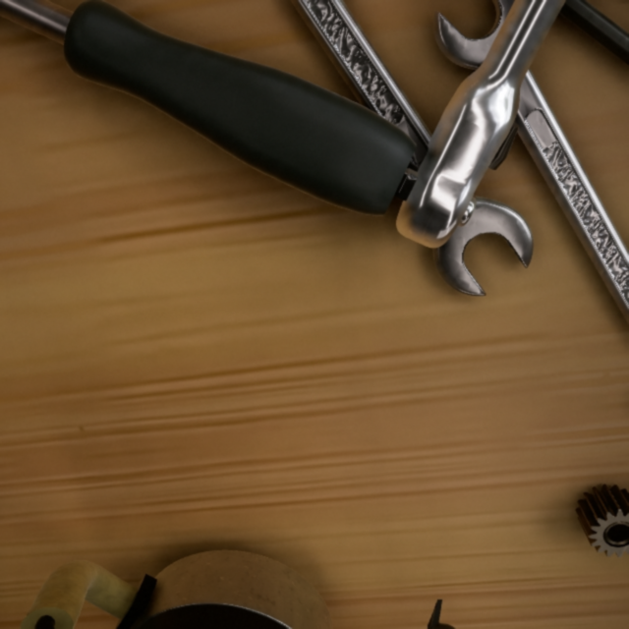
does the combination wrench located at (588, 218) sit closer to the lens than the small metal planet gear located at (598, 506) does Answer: yes
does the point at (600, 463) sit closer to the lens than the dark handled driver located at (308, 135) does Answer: no
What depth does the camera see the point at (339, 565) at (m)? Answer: 0.217 m
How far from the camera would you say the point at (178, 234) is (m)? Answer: 0.177 m
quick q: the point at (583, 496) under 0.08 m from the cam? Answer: no
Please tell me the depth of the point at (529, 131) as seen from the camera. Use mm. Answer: 155 mm
